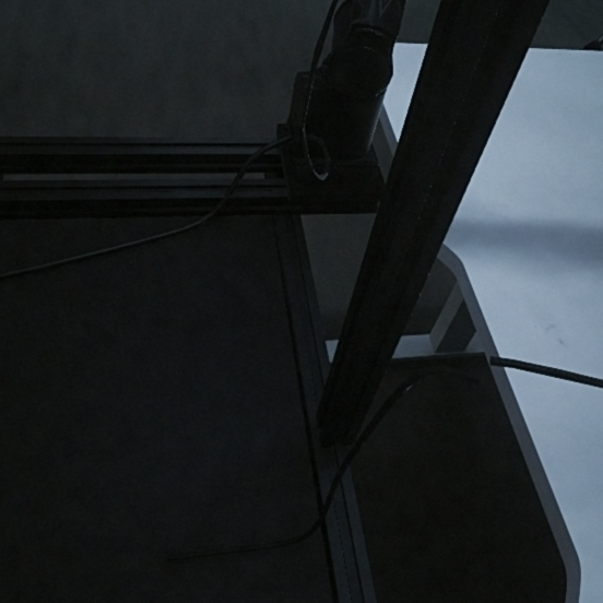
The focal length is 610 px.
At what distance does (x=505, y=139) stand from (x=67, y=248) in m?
0.575

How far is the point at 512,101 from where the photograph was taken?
881 millimetres

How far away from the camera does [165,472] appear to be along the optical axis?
0.508 metres

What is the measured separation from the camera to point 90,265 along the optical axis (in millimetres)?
624

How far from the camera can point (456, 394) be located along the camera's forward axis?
1449mm

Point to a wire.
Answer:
[74,259]

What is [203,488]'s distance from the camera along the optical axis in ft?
1.652

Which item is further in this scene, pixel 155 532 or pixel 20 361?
pixel 20 361

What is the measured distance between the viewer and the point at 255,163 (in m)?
0.737

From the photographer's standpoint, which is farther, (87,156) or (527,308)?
(87,156)

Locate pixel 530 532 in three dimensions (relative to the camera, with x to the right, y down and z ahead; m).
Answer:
(0.473, 0.477, 1.273)

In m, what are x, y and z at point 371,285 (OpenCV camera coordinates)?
(0.042, -0.010, 0.366)

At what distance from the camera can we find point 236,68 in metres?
2.137

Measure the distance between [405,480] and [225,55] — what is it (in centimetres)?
160.8

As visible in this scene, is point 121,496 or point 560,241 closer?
point 121,496

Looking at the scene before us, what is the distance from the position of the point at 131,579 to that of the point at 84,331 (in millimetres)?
226

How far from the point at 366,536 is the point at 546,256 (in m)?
0.759

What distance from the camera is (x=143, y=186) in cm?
66.7
